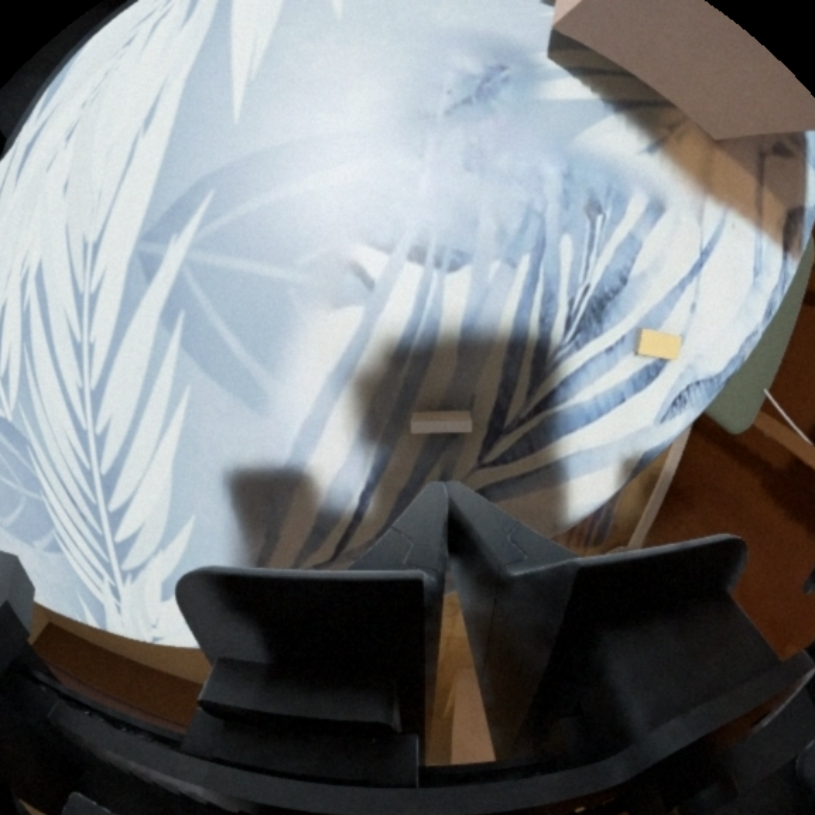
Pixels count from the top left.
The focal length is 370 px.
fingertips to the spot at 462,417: 3.0 cm
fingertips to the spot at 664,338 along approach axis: 2.2 cm
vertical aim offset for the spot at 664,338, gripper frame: Up: 5.1 cm
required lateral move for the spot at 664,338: Right
